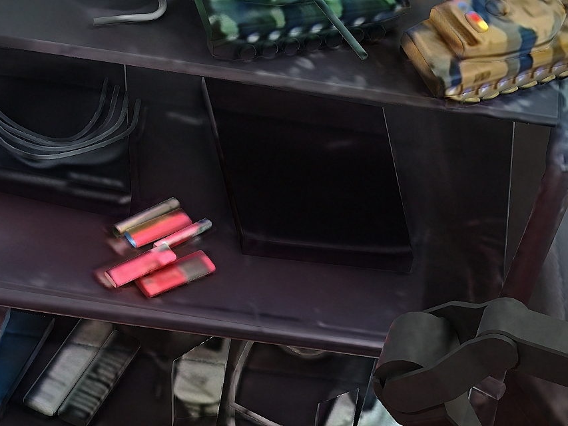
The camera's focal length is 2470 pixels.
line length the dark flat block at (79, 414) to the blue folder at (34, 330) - 0.4 feet.
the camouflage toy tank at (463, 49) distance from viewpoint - 8.1 feet.
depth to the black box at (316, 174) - 9.0 feet.
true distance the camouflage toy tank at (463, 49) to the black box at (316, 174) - 1.1 feet.
